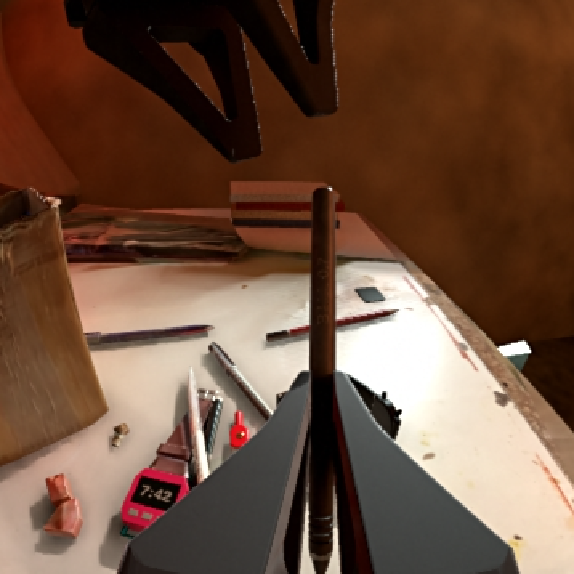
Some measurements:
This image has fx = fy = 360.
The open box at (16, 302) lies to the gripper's left.
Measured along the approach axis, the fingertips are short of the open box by 2.4 inches.
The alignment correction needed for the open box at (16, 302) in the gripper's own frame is 7.4 inches to the left and 0.5 inches down.
